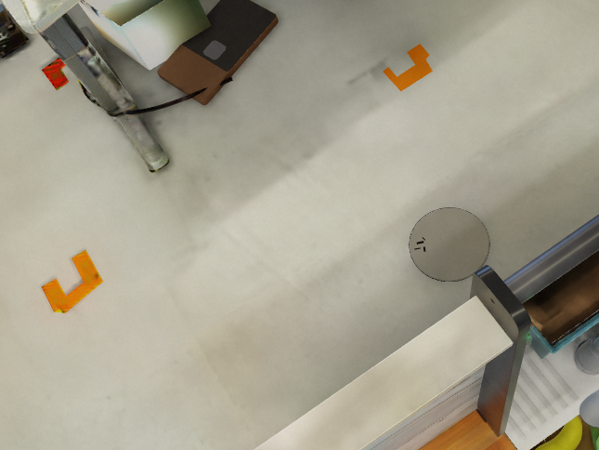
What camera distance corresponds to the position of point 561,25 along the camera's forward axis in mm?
1819

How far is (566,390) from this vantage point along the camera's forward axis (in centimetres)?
92.2

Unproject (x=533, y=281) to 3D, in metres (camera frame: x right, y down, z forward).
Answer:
(0.173, 0.042, 0.490)

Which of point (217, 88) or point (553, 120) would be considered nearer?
point (553, 120)

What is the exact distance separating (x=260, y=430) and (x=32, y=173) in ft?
3.30

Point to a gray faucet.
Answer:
(593,410)

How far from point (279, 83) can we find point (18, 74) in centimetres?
83.1

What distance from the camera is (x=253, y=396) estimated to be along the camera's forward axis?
1.60 m

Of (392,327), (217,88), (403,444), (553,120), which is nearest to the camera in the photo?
(403,444)

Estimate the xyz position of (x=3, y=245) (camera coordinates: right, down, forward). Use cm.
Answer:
(-81.2, 6.1, 191.5)

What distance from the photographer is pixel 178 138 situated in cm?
193.4

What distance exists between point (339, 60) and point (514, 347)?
1509 millimetres

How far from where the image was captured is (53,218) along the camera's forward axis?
191.6 centimetres

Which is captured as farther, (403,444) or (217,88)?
(217,88)

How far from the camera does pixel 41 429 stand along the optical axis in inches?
66.05

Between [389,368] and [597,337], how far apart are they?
1.568 ft

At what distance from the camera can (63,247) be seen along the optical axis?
1.87 meters

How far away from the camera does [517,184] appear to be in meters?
1.67
